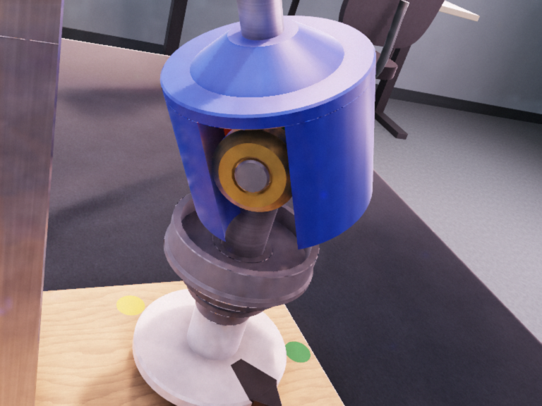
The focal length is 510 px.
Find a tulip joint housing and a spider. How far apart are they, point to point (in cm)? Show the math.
Tulip joint housing: at (205, 74), depth: about 14.0 cm
Spider: at (255, 178), depth: about 14.1 cm
Gap in the image plane: about 3.1 cm
Depth gap = 14.1 - 14.0 = 0.1 cm
Straight-line distance = sqrt(gap in the image plane^2 + depth gap^2) = sqrt(3.1^2 + 0.1^2) = 3.1 cm
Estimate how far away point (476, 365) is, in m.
0.300
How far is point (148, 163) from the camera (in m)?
0.392
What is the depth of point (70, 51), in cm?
54.8
